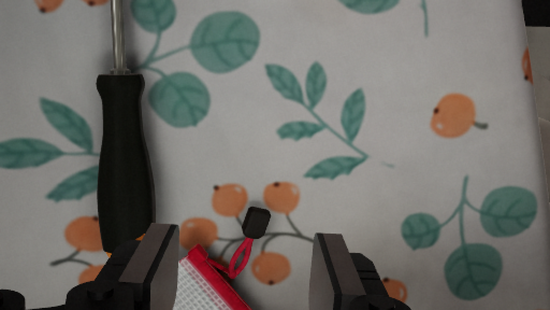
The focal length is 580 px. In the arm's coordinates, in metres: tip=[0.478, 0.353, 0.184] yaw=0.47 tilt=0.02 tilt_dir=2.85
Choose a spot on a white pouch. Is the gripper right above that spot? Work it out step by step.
White pouch: at (194, 292)
Spot straight below the gripper: (257, 141)
Error right in the image ≈ -0.028 m
Error up in the image ≈ -0.083 m
Image right, in the arm's axes = (cos(yaw), sin(yaw)) = (cos(0.47), sin(0.47)) = (0.892, 0.453)
Image up, in the arm's axes = (-sin(yaw), cos(yaw)) = (-0.453, 0.892)
Move = error right · image right + error up · image up = -0.028 · (0.892, 0.453) + (-0.083) · (-0.453, 0.892) = (0.013, -0.087) m
New position = tip + move = (0.478, 0.353) + (0.013, -0.087) = (0.491, 0.266) m
Distance to move = √(0.013² + (-0.087)²) = 0.088 m
Lined up (within 0.02 m)? 0.088 ≥ 0.02, so no
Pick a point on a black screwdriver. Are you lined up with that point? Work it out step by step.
Black screwdriver: at (121, 206)
Spot straight below the gripper: (257, 141)
Error right in the image ≈ -0.065 m
Error up in the image ≈ -0.030 m
Image right, in the arm's axes = (cos(yaw), sin(yaw)) = (cos(0.47), sin(0.47)) = (0.892, 0.453)
Image up, in the arm's axes = (-sin(yaw), cos(yaw)) = (-0.453, 0.892)
Move = error right · image right + error up · image up = -0.065 · (0.892, 0.453) + (-0.030) · (-0.453, 0.892) = (-0.044, -0.056) m
New position = tip + move = (0.478, 0.353) + (-0.044, -0.056) = (0.434, 0.297) m
Distance to move = √((-0.044)² + (-0.056)²) = 0.071 m
Lined up (within 0.02 m)? 0.071 ≥ 0.02, so no
